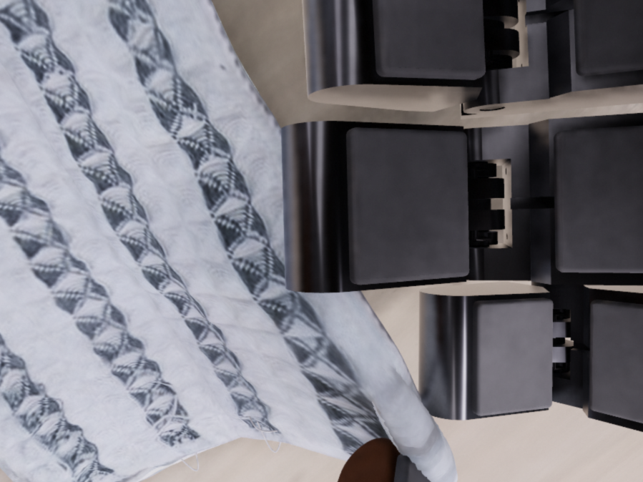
**Give me the range from the camera to pixel <322, 244>. Round it. Answer in a sentence.**
Relative to the camera, pixel <322, 244> sits at a depth of 9 cm.

**How big is the depth gap between pixel <154, 443> and pixel <385, 242>? Round it. Answer in a sentence.**
The distance from the camera to pixel <154, 443> minus the distance to pixel <385, 242> comes out to 9 cm.

**Say the depth of pixel <350, 328>. Round it. Answer in a sentence.**
Looking through the camera, pixel <350, 328> is about 12 cm away.

**At what distance from the camera does pixel <268, 264> appear? Round it. Answer in a sentence.**
As far as I can tell, pixel <268, 264> is 12 cm from the camera.

**What's the z-distance of pixel <33, 95> from the camera? Round it. Answer in a sentence.**
Pixel <33, 95> sits 13 cm from the camera.

**Compute the depth of pixel <291, 383> in camera coordinates. Round it. Answer in a sentence.**
The distance from the camera to pixel <291, 383> is 14 cm.

**Find the real distance, not the image one, between pixel <33, 95> and pixel <350, 328>. Round it. Answer in a sentence.**
Going straight from pixel <33, 95> to pixel <350, 328> covers 10 cm.

